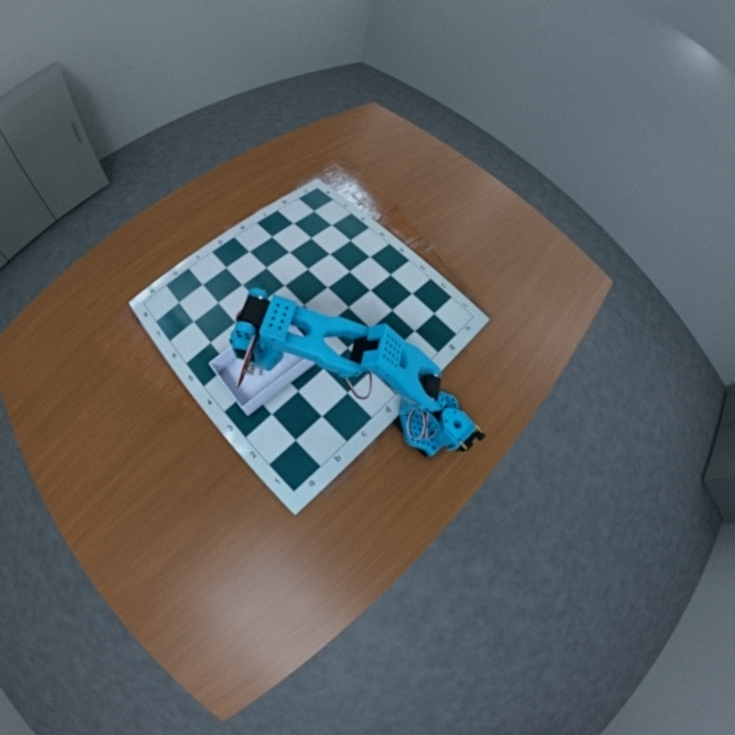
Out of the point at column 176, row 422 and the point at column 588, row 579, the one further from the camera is the point at column 588, row 579.
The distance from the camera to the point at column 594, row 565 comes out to 1207 mm.
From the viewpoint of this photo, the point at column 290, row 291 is 641 mm away.
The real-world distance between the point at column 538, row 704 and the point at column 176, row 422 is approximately 1793 mm.
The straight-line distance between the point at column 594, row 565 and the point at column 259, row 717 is 1529 mm.
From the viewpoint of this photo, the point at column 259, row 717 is 840 mm away.
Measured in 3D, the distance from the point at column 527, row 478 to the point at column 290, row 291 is 1207 mm.
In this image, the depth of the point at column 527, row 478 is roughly 1323 mm.
